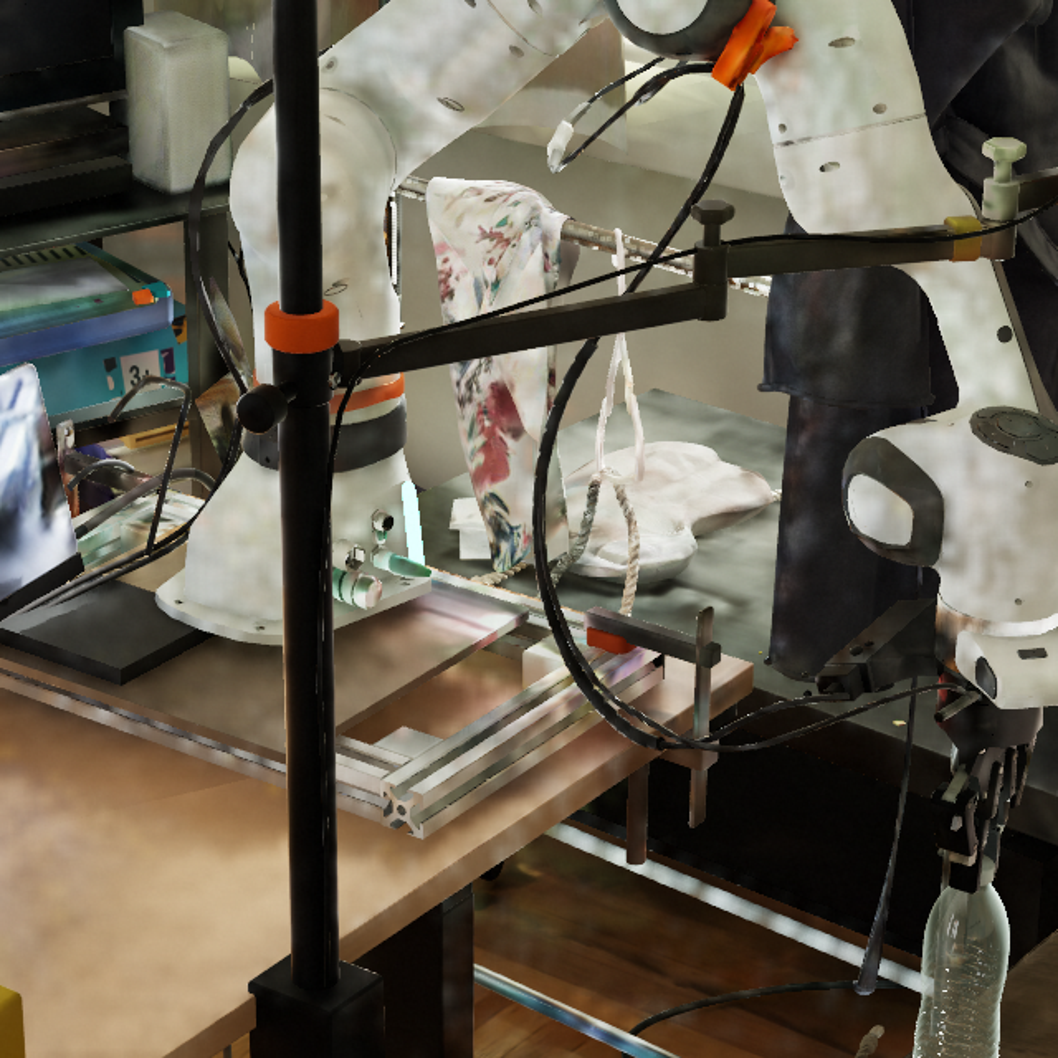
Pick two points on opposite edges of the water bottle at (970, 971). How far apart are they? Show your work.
Actual span ~ 6.0 cm
Endpoints: (922, 967), (1004, 975)
Span in the image = sqrt((1004 - 922)**2 + (975 - 967)**2) = 82 px
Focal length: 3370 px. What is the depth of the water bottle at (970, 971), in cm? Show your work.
Distance = focal length * actual span / span in the image = 3370 * 6.0 / 82 = 246.6 cm
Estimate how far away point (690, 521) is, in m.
3.50
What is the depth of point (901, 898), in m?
3.32
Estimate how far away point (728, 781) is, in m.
3.54
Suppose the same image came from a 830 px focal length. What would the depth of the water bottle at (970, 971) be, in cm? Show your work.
Distance = focal length * actual span / span in the image = 830 * 6.0 / 82 = 60.7 cm
